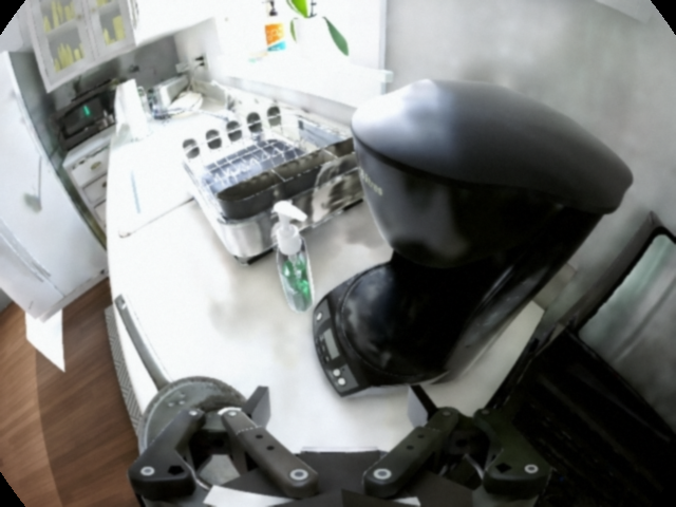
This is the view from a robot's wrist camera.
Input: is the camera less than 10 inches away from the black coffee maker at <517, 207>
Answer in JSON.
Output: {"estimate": true}
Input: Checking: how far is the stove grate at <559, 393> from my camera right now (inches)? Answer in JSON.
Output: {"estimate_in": 10.4}
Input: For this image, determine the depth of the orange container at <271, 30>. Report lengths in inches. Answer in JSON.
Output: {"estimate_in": 23.4}
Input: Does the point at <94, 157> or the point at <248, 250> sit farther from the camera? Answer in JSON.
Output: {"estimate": "point at <94, 157>"}
